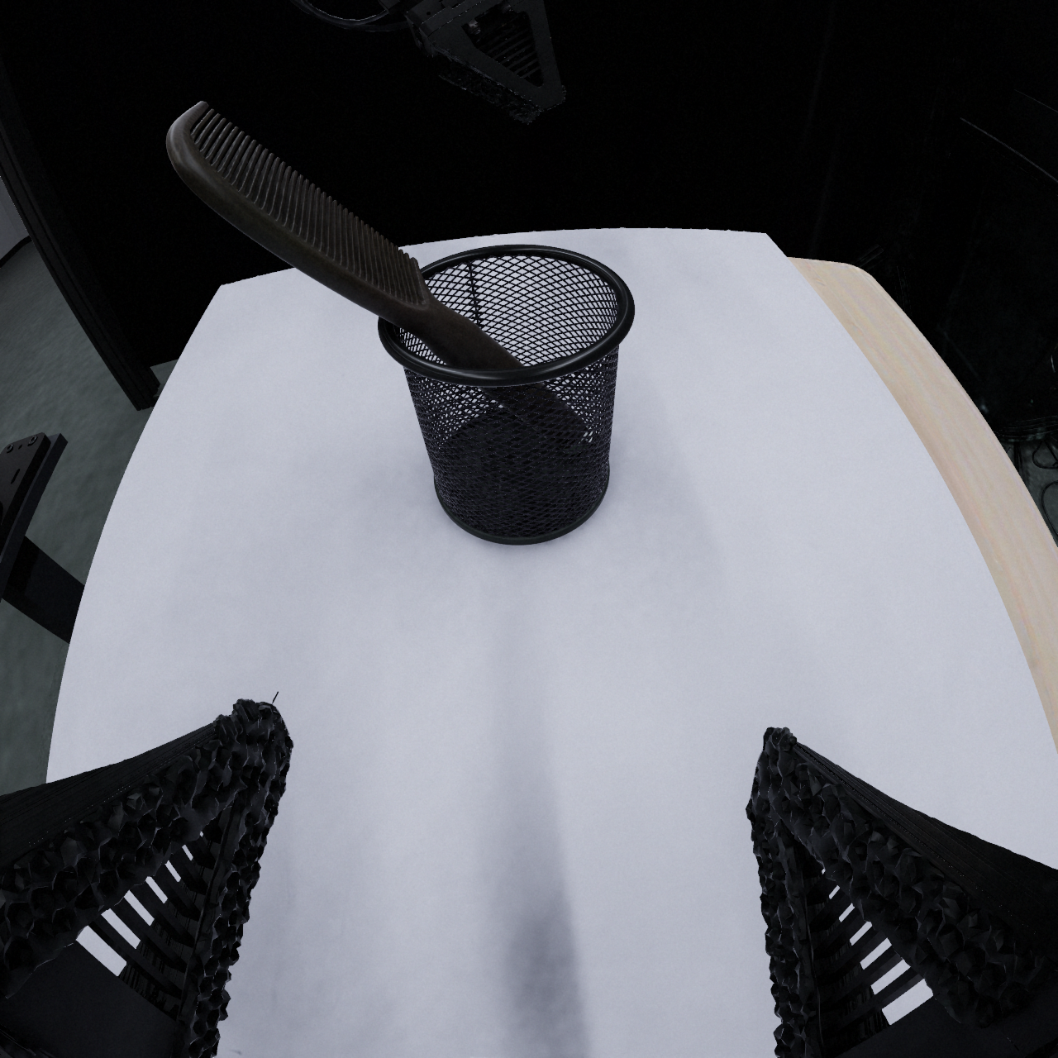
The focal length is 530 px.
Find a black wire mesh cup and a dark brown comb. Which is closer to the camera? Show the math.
Black wire mesh cup: pixel (507, 490), depth: about 24.8 cm
Dark brown comb: pixel (270, 208), depth: about 11.5 cm
Depths: 11.5 < 24.8
Closer: dark brown comb
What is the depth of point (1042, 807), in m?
0.14
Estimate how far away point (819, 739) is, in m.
0.18
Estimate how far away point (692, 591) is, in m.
0.22
